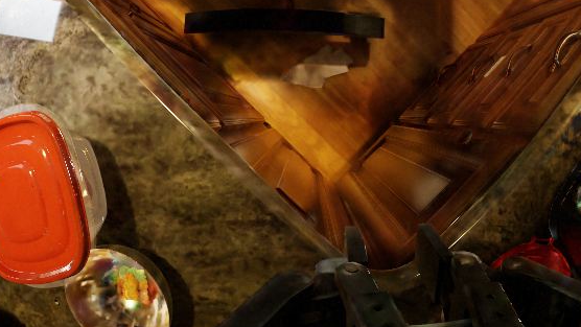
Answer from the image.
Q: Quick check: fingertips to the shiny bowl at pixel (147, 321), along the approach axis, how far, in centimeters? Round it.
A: Around 15 centimeters.
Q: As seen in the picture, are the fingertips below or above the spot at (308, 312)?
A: Above.
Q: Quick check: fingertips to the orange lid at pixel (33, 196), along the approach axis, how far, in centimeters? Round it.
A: Around 9 centimeters.
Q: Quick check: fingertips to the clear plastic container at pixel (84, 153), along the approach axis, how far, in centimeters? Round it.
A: Around 15 centimeters.
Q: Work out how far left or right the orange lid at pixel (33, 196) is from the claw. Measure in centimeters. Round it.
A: 28 centimeters to the left.
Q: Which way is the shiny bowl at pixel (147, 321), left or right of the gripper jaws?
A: Left.
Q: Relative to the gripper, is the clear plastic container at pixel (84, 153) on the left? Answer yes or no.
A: Yes.
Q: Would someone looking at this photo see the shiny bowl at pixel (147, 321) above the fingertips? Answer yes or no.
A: No.
